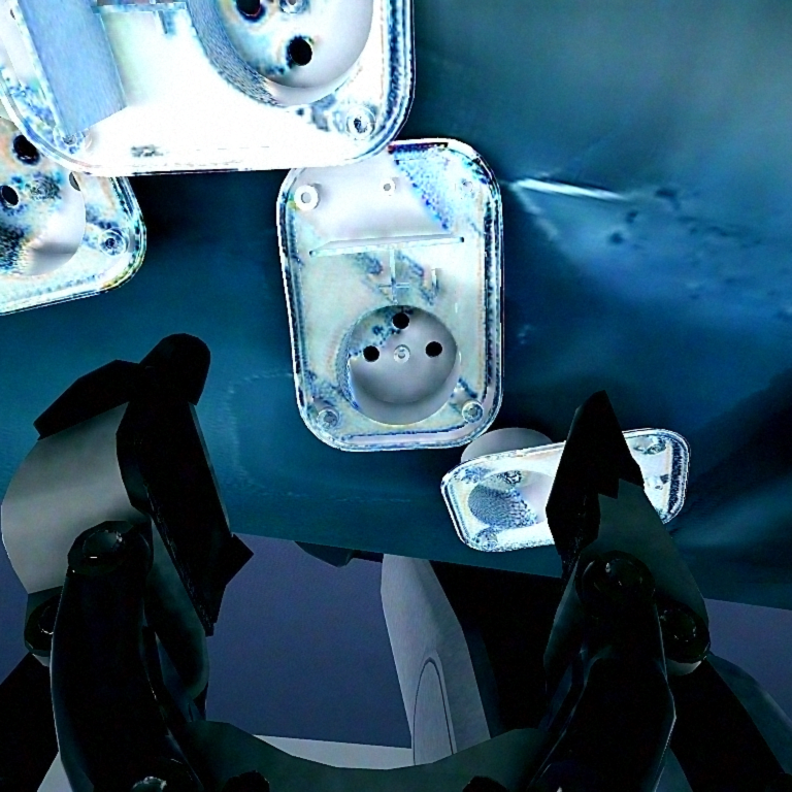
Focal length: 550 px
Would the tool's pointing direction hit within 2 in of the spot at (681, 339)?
nope
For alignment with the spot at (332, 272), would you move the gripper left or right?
left
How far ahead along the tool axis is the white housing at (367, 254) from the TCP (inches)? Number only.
1.3
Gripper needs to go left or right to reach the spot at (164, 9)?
left
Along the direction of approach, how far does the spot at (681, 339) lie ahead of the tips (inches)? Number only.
1.9
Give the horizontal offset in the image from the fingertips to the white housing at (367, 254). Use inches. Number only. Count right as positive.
-0.3
